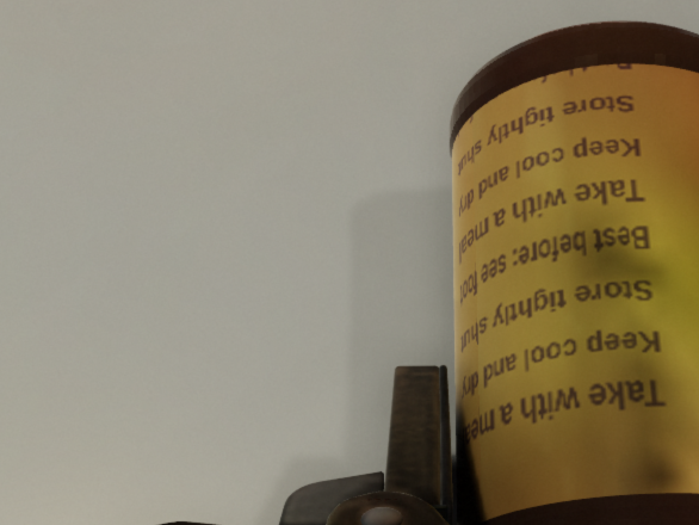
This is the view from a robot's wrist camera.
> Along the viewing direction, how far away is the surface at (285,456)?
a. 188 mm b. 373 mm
a
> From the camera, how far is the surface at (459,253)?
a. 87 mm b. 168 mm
b
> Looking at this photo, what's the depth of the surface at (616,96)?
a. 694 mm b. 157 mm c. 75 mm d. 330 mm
b
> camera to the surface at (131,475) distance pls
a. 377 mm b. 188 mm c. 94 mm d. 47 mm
b
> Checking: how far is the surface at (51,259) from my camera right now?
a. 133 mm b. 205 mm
b
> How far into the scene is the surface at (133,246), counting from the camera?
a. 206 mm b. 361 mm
a
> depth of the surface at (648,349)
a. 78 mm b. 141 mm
b
